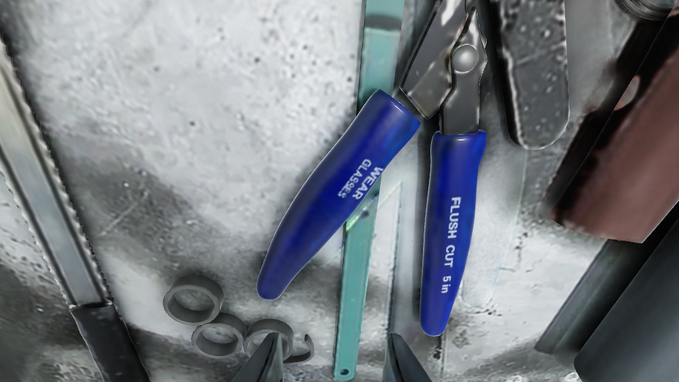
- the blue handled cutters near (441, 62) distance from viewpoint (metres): 0.10
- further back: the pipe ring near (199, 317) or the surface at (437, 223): pipe ring near (199, 317)
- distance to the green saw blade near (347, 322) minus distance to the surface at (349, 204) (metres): 0.04
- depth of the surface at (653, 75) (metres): 0.10
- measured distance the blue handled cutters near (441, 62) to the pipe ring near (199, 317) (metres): 0.14
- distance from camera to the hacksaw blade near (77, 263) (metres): 0.13
